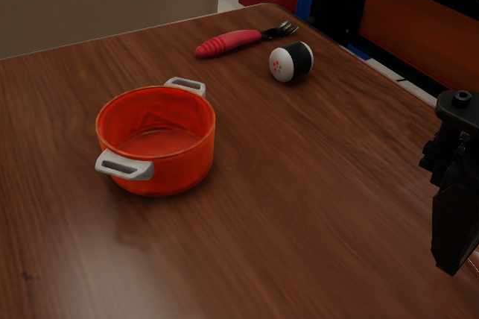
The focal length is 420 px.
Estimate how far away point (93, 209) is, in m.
0.295
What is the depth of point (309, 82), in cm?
42.1
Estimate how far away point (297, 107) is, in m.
0.389
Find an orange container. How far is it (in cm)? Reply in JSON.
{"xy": [178, 124], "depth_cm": 35.3}
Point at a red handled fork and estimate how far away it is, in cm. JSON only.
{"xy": [241, 37], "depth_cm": 45.6}
